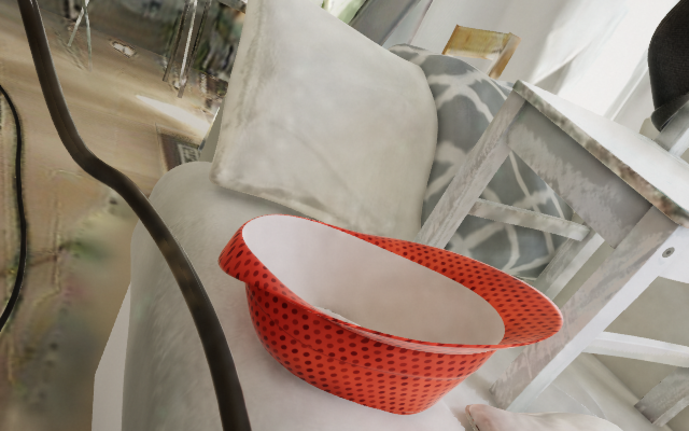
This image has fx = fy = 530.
Input: Estimate depth: the white chair at x=647, y=223. (Unit: inches) Number only.
Output: 17.3
Input: Estimate depth: pixel x=365, y=60. (Unit: inches) Number only.
Output: 29.2
Input: Estimate depth: the beige cushion at x=348, y=117. (Unit: inches) Number only.
Output: 27.6
Input: Estimate depth: the red hat at x=399, y=357. (Unit: inches) Number only.
Output: 14.0
Input: Estimate depth: pixel x=248, y=32. (Unit: inches) Number only.
Output: 28.3
Input: Estimate depth: pixel x=552, y=318. (Unit: inches) Number only.
Output: 15.4
Input: What's the length of the vector from pixel x=365, y=60 to the red hat at x=399, y=357? (Unit: inches) Number only.
Output: 19.4
